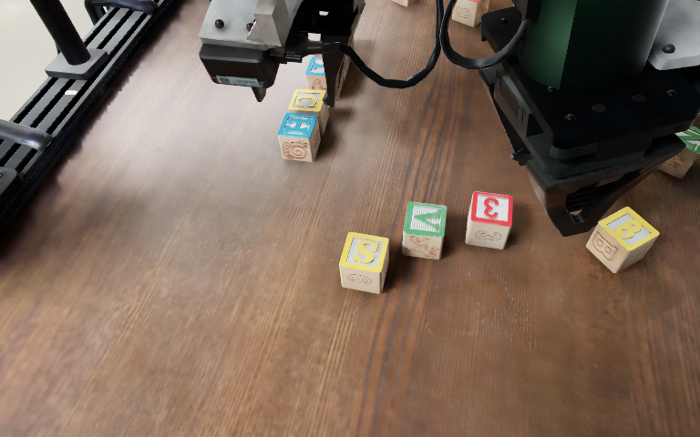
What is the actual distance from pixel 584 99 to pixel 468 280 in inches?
7.11

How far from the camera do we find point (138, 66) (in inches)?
22.20

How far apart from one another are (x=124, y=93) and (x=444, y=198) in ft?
1.16

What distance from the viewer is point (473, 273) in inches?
14.99

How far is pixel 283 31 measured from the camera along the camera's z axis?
29.3 centimetres

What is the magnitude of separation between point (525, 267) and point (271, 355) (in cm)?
19.7

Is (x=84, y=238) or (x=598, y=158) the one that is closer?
(x=598, y=158)

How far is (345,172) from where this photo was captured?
450 mm

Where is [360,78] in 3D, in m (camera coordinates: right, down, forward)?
(0.011, -0.146, 0.530)

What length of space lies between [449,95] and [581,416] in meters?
0.32

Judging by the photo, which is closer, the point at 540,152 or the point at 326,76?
the point at 540,152

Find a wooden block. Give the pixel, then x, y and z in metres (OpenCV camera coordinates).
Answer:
(493,221), at (0.105, 0.002, 0.371)

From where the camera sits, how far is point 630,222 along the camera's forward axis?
0.36 m

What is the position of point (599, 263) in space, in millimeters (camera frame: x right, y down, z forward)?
(186, 34, 381)

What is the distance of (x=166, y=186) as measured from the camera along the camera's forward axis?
45.1 cm

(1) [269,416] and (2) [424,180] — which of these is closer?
(1) [269,416]

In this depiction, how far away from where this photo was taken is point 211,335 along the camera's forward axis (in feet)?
1.18

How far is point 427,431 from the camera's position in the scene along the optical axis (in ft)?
1.03
